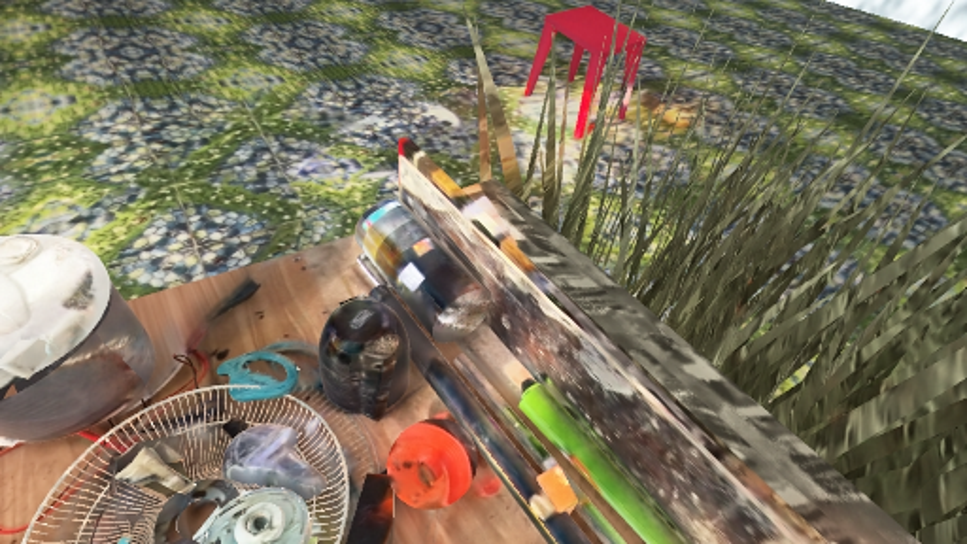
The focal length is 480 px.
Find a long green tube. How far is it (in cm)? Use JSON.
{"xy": [637, 516], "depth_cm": 61.3}
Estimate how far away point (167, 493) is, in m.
0.573
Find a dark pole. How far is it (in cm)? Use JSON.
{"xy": [501, 459], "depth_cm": 63.7}
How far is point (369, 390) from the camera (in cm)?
66.1
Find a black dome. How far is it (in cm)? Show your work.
Pixel: (382, 373)
Opposite edges: (364, 293), (364, 415)
Span in the image = 415 - 293 = 122 px
True span: about 17.7 cm
Depth = focal length * true span / span in the image = 480 * 17.7 / 122 = 69.6 cm
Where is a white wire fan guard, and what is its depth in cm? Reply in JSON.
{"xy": [208, 490], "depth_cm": 58.6}
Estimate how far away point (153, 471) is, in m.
0.566
